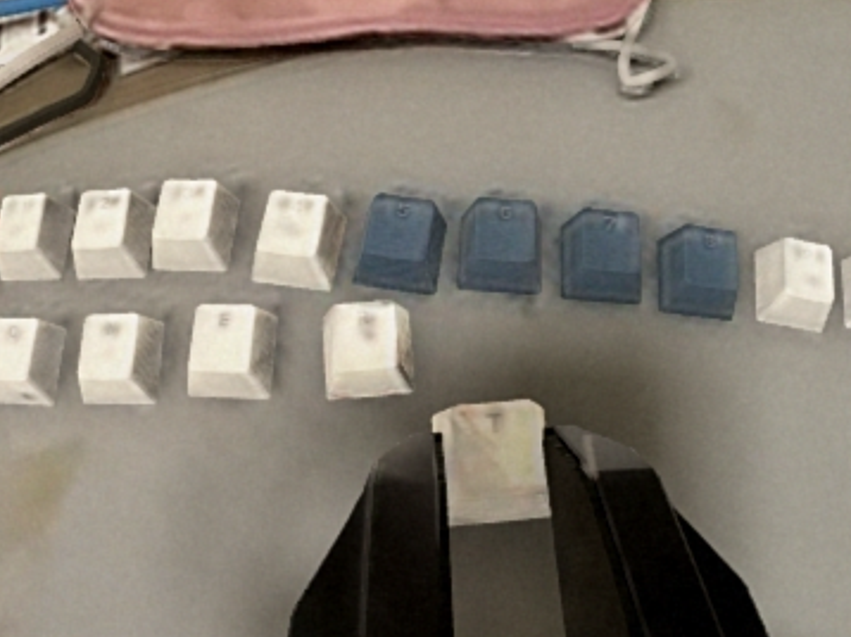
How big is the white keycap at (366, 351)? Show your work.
True size ≈ 1.9 cm
Opposite edges: (362, 302), (371, 396)
Apparent size = sqrt((371 - 362)^2 + (396 - 302)^2) = 94 px
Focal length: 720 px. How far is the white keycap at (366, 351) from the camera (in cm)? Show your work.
Distance from the camera = focal length * true size / apparent size = 720 * 1.9 / 94 = 14.6 cm
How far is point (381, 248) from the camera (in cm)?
14.5
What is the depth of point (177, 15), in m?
0.163
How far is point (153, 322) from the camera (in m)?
0.144
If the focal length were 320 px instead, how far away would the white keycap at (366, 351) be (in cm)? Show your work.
Distance from the camera = focal length * true size / apparent size = 320 * 1.9 / 94 = 6.5 cm
